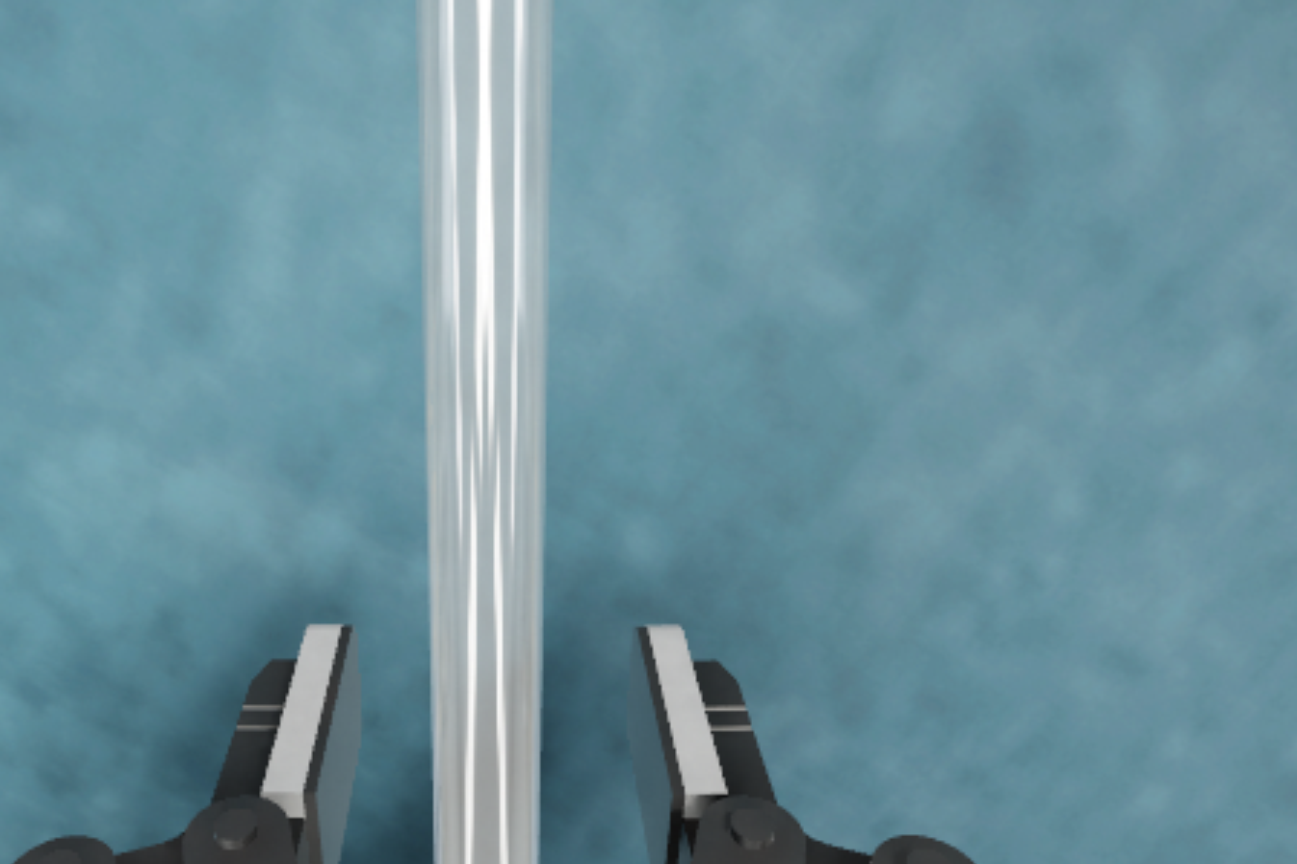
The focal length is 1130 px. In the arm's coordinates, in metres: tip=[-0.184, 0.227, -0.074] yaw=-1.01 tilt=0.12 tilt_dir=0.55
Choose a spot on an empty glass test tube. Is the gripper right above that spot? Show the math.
Empty glass test tube: pixel (489, 848)
Spot straight below the gripper: (494, 626)
Offset right in the picture ≈ -0.001 m
Offset up in the picture ≈ -0.044 m
Picture right, in the arm's axes = (cos(yaw), sin(yaw)) = (cos(-1.01), sin(-1.01)) = (0.532, -0.847)
Picture up, in the arm's axes = (-sin(yaw), cos(yaw)) = (0.847, 0.532)
Move = offset right * picture right + offset up * picture up = -0.001 * (0.532, -0.847) + (-0.044) * (0.847, 0.532) = (-0.038, -0.023) m
Target = tip + move = (-0.184, 0.227) + (-0.038, -0.023) = (-0.222, 0.204) m
Length of the move = sqrt((-0.038)^2 + (-0.023)^2) = 0.044 m
Lined up (within 0.02 m)? 0.044 >= 0.02, so no
